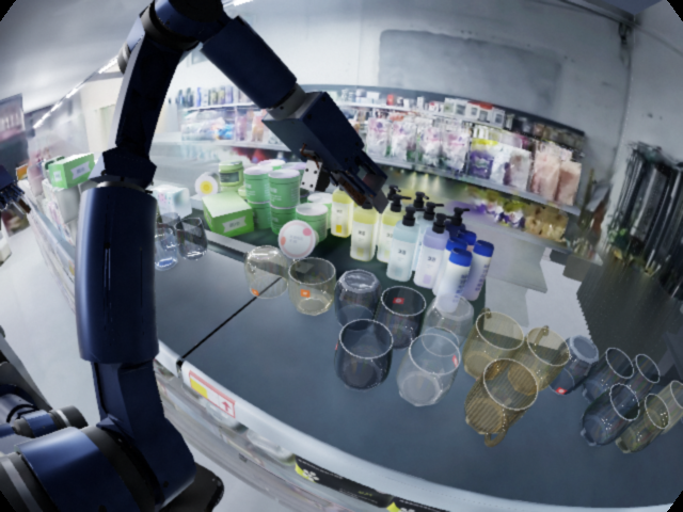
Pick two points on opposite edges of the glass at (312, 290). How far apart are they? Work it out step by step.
Actual size ≈ 11.3 cm
Edge pixels: (312, 258), (312, 315)
Size in pixels = 315 - 258 = 57 px
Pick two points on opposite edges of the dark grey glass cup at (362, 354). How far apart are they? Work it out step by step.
Actual size ≈ 7.7 cm
Edge pixels: (336, 350), (391, 359)
Size in pixels = √((391 - 336)² + (359 - 350)²) = 56 px
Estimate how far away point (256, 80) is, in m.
0.209
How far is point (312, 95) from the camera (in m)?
0.246
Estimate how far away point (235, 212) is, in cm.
82.3
